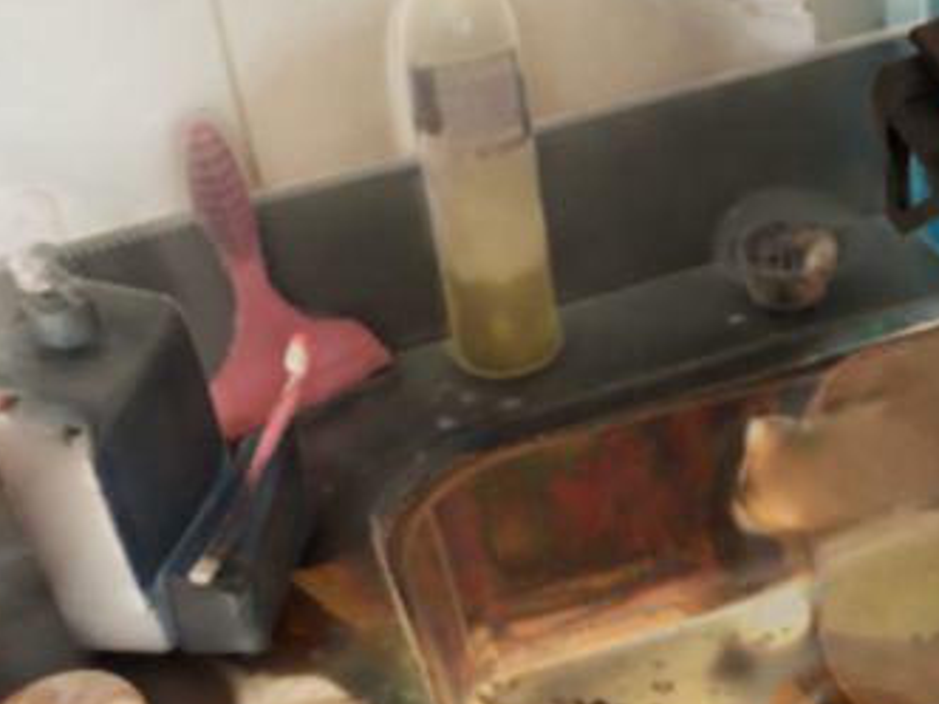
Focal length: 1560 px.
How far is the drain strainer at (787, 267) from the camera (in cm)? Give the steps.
Real span ~ 5.4 cm
Edge pixels: (735, 267), (834, 267)
Span in pixels = 834 - 735 = 99 px
Depth = focal length * real span / span in pixels = 1560 * 5.4 / 99 = 85.1 cm
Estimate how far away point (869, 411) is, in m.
0.898
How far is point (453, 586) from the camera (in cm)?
85.8
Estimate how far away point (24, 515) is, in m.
0.679
